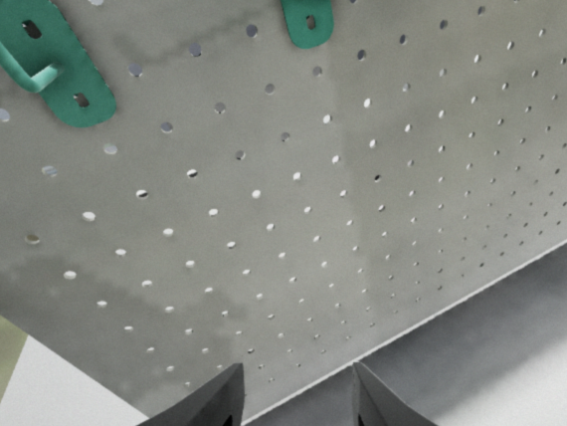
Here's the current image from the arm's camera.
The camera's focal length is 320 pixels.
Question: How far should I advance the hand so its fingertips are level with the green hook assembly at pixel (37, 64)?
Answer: 3.8 cm

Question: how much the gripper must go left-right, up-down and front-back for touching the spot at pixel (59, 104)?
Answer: 9.6 cm to the left, 8.9 cm up, 4.4 cm forward

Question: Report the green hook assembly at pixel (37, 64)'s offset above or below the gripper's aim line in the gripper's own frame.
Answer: 10.3 cm up

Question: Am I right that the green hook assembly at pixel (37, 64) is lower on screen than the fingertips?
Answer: no

